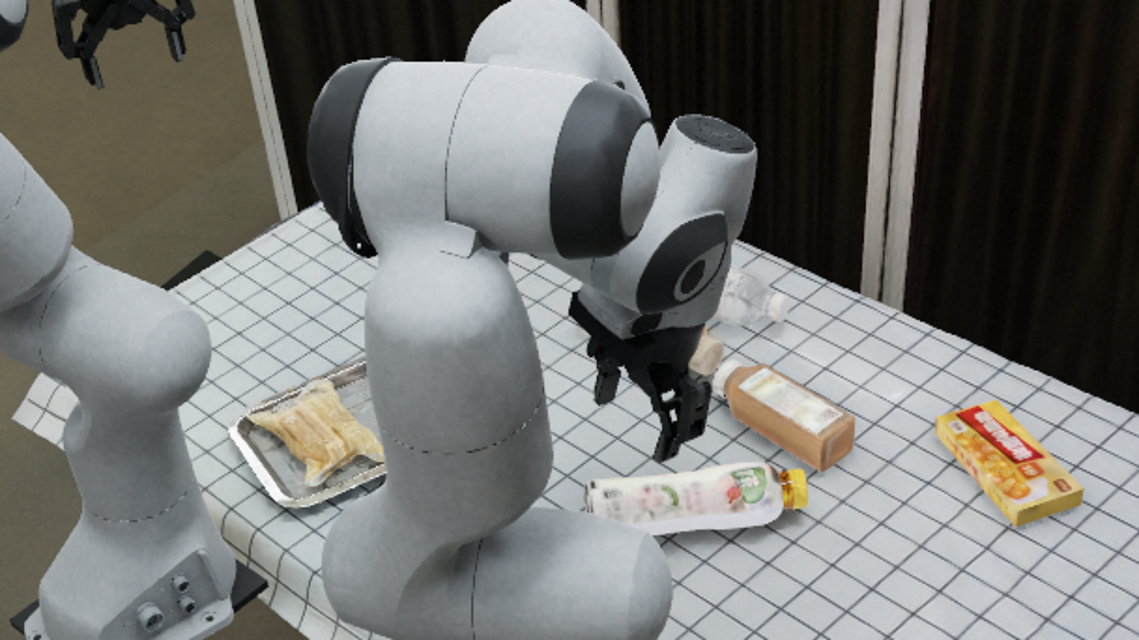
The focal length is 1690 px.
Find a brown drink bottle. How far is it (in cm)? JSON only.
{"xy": [810, 435], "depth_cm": 171.2}
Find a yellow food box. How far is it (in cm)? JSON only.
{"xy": [1027, 466], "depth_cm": 167.6}
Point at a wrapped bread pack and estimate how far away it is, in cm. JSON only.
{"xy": [335, 436], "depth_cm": 181.2}
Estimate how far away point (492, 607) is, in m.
1.171
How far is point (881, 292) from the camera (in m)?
2.402
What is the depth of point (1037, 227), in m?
2.276
